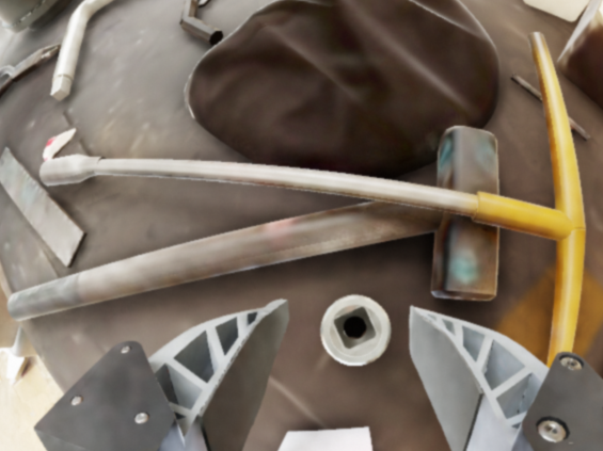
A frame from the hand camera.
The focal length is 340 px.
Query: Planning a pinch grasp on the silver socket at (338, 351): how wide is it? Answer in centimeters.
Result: About 2.3 centimeters
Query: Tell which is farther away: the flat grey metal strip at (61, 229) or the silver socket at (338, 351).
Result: The flat grey metal strip
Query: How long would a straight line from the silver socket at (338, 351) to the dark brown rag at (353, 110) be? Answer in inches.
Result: About 3.9 inches
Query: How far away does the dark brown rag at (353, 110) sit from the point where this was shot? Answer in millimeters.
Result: About 134 millimeters
